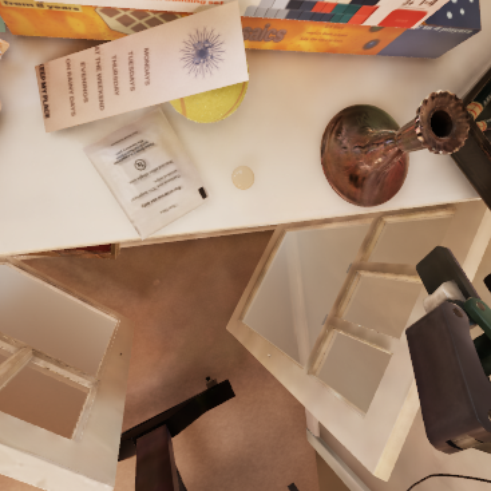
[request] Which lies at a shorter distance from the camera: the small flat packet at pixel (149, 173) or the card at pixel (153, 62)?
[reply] card
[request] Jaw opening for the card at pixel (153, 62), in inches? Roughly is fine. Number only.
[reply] 2
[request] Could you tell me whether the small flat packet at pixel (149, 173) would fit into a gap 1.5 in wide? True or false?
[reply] false
